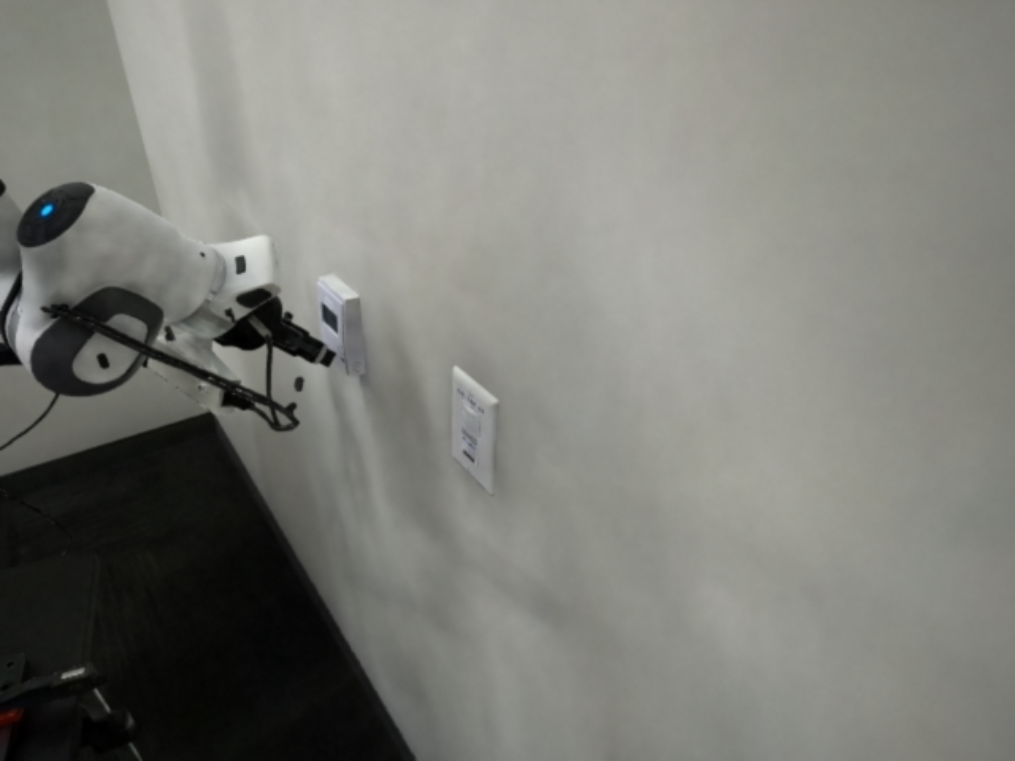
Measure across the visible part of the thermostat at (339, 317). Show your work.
Physical span ≈ 12.7 cm
Edges: (336, 277), (345, 374)
Span in the image = √((345 − 336)² + (374 − 277)²) = 97 px
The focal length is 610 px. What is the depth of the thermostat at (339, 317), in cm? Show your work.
Depth = focal length × physical span ÷ span in the image = 610 × 12.7 ÷ 97 = 79.9 cm
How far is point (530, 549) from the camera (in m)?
0.607
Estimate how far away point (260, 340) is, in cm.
66.9
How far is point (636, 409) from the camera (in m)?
0.425
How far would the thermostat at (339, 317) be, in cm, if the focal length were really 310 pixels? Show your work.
Depth = focal length × physical span ÷ span in the image = 310 × 12.7 ÷ 97 = 40.6 cm
